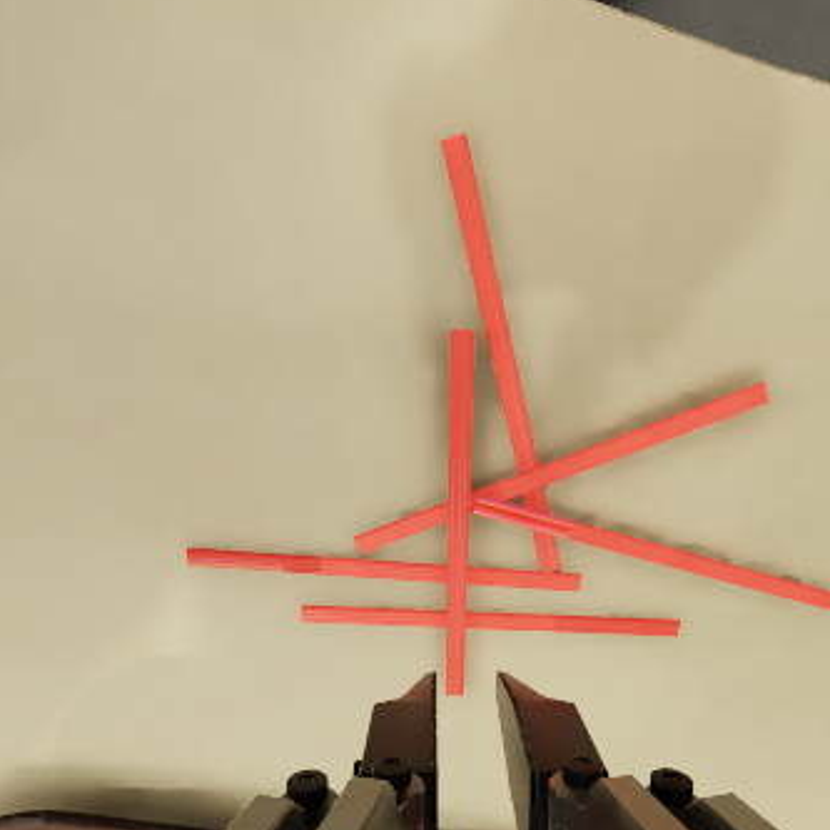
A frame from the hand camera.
Is the red stirrer seen at (457, 641) positioned less than 30 millimetres from the arm's fingertips?
no
how far till the fingertips are even with point (544, 529)
Give it in millimetres.
approx. 35 millimetres
Robot self-check: advance 10 millimetres in gripper direction; still short of point (514, 375)?
yes
Point (544, 529): lateral and vertical shift needed to align the TCP in millimetres?
right 26 millimetres; up 34 millimetres
Am I supposed to move up or down in my camera frame to point at point (514, 375)?
up
